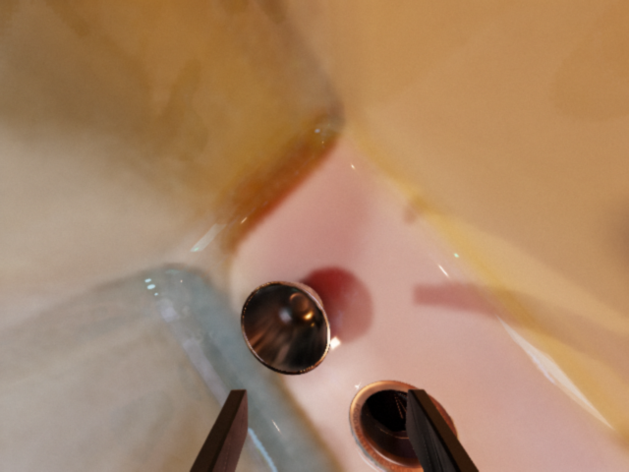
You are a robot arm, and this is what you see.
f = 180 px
distance from the surface at (379,434) to the metal bowl at (298,329) is roughly 0.181 m
Relative to the camera, the metal bowl at (298,329) sits at a depth of 0.224 m.
Measured from the camera, the surface at (301,294) is 0.228 m away.
The z-distance from the camera to the surface at (209,446) is 0.061 m.
Seen from the camera, the surface at (379,434) lies at a depth of 0.241 m.
From the look of it, the surface at (414,392) is 0.080 m from the camera.
In this photo, of the surface at (376,388) and the surface at (417,446), the one closer to the camera is the surface at (417,446).
